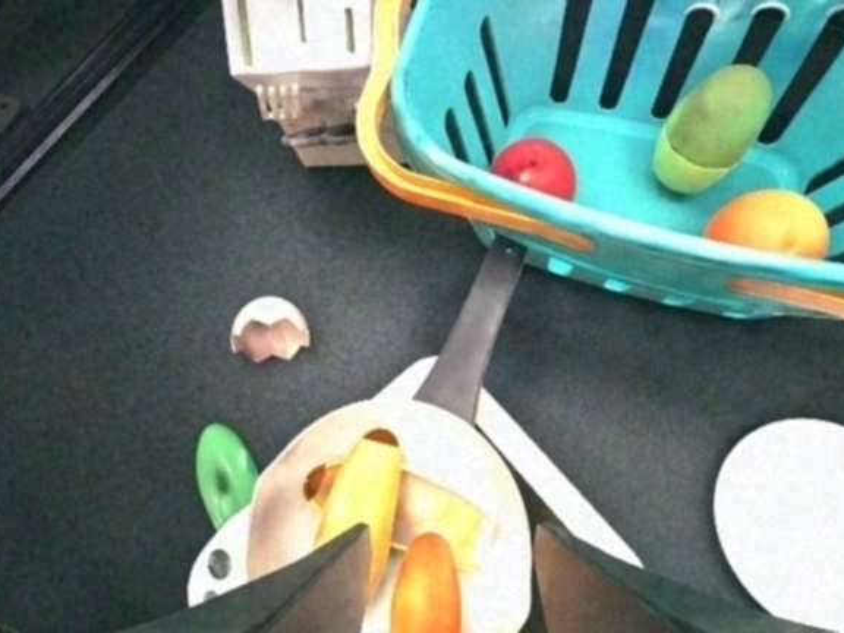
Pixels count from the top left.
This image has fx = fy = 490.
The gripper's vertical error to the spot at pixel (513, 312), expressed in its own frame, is 3.4 centimetres down.
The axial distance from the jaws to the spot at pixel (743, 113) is 18.2 centimetres.
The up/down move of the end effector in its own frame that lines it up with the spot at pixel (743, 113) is 7.6 centimetres up.
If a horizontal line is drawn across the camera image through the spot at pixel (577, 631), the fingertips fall above it.
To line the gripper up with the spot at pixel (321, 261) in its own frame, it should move 7.9 centimetres left and 1.6 centimetres down.
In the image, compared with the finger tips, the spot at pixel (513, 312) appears higher.
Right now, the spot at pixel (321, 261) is 22.9 centimetres from the gripper tips.
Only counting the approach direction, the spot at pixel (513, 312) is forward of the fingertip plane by 17.7 centimetres.
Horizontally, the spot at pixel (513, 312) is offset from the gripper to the right.
